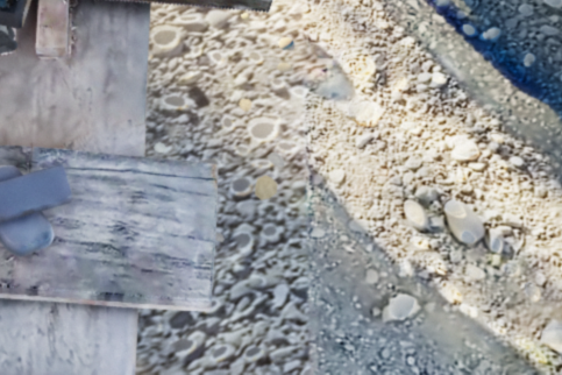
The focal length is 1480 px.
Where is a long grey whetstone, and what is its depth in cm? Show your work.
Pixel: (44, 184)
Edge pixels: (2, 180), (13, 218)
Size in pixels = √((13 − 2)² + (218 − 180)²) = 40 px
Physical size ≈ 5.0 cm
Distance = focal length × physical size ÷ size in pixels = 1480 × 5.0 ÷ 40 = 185.0 cm
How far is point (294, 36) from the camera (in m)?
2.98
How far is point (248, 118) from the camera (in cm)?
286.7
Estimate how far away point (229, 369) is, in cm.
260.1
